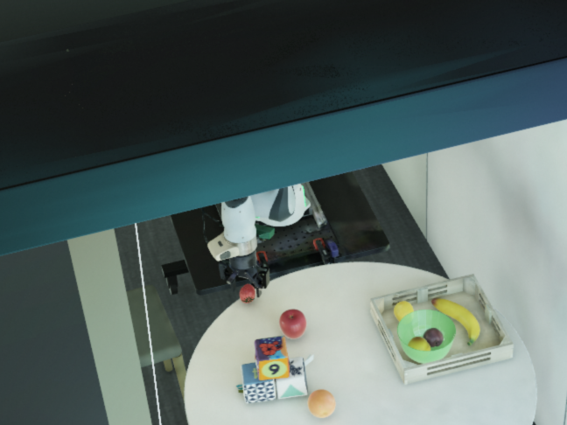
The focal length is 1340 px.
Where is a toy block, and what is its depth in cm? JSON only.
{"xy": [255, 385], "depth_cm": 344.8}
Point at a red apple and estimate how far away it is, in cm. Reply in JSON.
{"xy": [290, 327], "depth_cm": 360.4}
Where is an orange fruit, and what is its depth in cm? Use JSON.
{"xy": [316, 405], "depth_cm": 339.8}
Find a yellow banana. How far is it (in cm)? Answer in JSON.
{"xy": [473, 332], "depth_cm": 357.3}
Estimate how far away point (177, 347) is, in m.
4.504
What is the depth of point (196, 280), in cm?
395.8
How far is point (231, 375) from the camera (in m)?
3.578
